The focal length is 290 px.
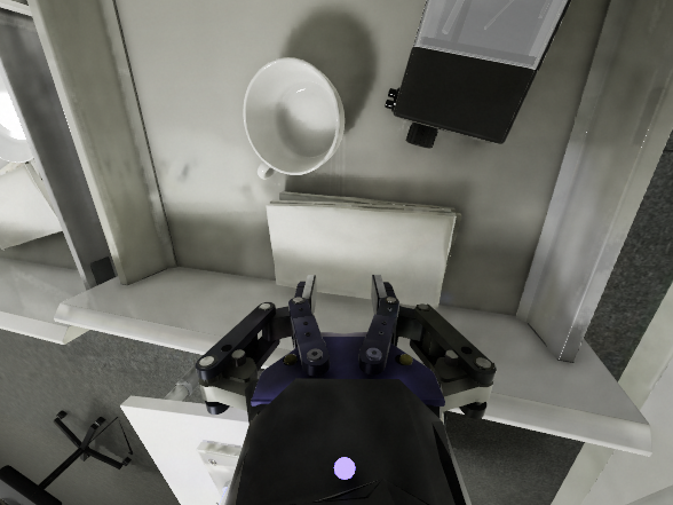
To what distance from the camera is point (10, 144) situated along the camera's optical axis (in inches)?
17.31

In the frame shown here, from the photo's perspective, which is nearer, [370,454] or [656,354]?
[370,454]

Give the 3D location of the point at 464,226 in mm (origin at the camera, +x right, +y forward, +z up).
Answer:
(140, 312, 29)

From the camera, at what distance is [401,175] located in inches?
12.27

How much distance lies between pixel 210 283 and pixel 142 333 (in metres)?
0.103

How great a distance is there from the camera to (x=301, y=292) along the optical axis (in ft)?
0.649

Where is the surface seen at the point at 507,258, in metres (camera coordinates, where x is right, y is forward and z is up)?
(0.188, 0.312, -0.006)

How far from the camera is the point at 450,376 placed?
0.418 feet

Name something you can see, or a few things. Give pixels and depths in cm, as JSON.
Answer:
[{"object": "white teacup", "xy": [299, 113], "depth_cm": 31.1}]

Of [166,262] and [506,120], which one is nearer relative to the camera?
[506,120]

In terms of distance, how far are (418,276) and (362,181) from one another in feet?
0.403

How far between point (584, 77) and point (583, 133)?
45 millimetres

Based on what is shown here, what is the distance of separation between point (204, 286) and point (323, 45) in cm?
32.2

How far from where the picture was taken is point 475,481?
1424mm

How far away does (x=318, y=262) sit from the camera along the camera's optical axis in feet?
1.101

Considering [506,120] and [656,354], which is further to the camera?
[656,354]

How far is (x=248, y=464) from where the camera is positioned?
78 mm

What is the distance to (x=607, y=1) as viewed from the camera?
8.71 inches
